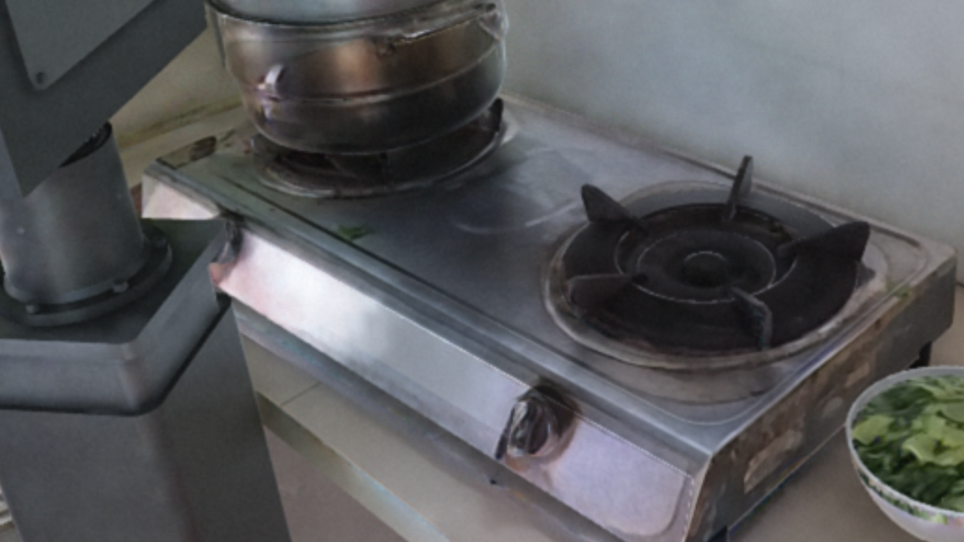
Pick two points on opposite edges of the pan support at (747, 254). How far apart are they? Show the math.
Real size ≈ 25.3 cm
Opposite edges: (559, 289), (870, 232)
Apparent size = sqrt((870 - 559)^2 + (289 - 232)^2) = 316 px
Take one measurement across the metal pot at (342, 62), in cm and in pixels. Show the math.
Real size ≈ 26.1 cm
Opposite edges: (225, 63), (504, 58)
Apparent size = sqrt((504 - 225)^2 + (63 - 58)^2) = 279 px
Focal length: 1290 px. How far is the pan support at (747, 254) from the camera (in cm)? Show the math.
Distance = focal length * real size / apparent size = 1290 * 25.3 / 316 = 103.3 cm
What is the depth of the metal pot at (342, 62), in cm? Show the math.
Distance = focal length * real size / apparent size = 1290 * 26.1 / 279 = 120.7 cm
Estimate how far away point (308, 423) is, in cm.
108.4
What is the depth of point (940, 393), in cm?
89.9
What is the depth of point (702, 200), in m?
1.116
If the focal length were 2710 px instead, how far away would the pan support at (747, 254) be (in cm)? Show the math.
Distance = focal length * real size / apparent size = 2710 * 25.3 / 316 = 217.0 cm
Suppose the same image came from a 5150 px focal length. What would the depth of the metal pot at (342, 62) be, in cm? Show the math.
Distance = focal length * real size / apparent size = 5150 * 26.1 / 279 = 481.8 cm
